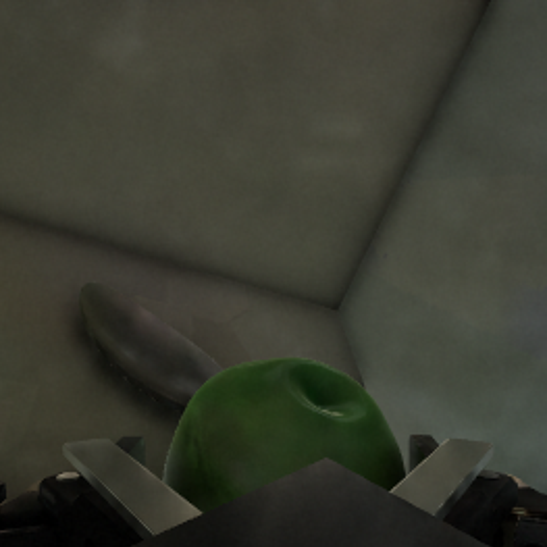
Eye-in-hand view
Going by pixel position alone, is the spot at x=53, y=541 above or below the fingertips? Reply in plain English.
In the photo, the spot at x=53, y=541 is below the fingertips.
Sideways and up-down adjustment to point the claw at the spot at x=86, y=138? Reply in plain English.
Slide 79 mm to the left and 108 mm up.
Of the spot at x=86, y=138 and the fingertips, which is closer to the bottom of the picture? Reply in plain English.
The fingertips are nearer the bottom of the picture than the spot at x=86, y=138.
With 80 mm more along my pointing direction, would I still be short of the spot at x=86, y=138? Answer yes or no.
Yes.
